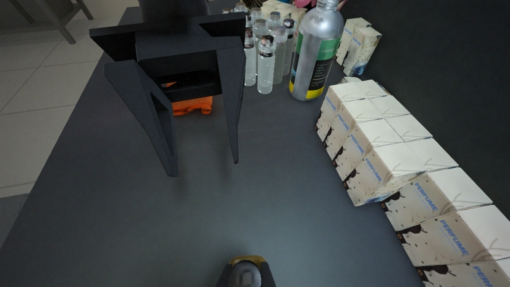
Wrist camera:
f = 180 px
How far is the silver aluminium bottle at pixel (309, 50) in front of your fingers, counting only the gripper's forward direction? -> 0.268 m.
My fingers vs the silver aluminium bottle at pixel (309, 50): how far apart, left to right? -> Around 0.093 m to the right.
